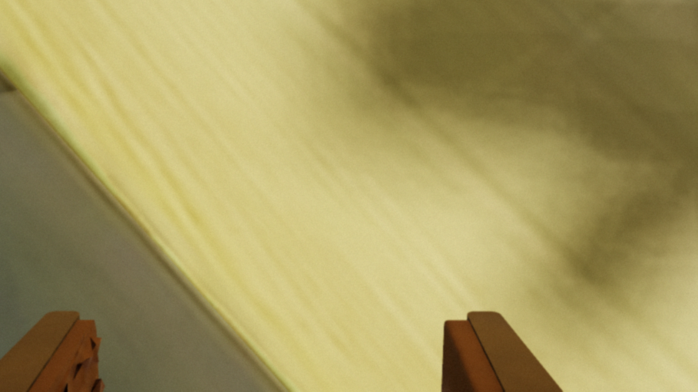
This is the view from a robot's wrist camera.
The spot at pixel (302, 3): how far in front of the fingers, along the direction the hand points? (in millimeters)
It's 110 mm.
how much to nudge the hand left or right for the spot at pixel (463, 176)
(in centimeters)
Looks like 4.2 cm to the right.
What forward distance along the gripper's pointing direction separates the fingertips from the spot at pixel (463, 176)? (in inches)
Something like 3.6 in.
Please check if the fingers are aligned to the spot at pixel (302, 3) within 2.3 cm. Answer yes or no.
no
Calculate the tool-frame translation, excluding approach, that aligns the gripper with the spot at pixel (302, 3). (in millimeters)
It's 3 mm to the right and 44 mm up in the gripper's frame.
